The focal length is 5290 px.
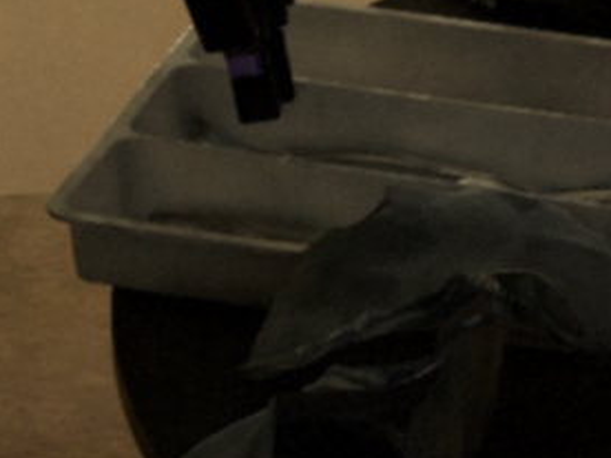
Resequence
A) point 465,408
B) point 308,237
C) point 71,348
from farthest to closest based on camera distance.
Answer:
point 71,348 → point 308,237 → point 465,408

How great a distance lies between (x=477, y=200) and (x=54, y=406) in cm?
151.5

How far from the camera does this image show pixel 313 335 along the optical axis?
250.3cm

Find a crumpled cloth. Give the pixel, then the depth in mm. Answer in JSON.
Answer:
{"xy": [565, 282], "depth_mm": 2480}

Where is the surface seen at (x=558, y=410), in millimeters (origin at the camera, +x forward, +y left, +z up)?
(2500, -120, -86)

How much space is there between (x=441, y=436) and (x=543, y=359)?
0.588 feet

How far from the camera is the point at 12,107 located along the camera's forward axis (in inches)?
177.99

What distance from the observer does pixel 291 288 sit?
2.527 meters

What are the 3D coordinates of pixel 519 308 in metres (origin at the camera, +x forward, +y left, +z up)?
(2.415, -0.097, -0.036)

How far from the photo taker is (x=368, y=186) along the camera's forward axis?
2631mm

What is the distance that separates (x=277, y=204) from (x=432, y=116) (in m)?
0.109

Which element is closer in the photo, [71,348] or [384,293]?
[384,293]

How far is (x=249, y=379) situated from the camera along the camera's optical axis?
2.527m

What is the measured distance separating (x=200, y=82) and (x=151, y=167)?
9.4cm

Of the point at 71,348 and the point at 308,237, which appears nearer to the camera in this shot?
the point at 308,237

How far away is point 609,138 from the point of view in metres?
2.684

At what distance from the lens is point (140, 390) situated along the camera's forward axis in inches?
99.07

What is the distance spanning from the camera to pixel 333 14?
280.9cm
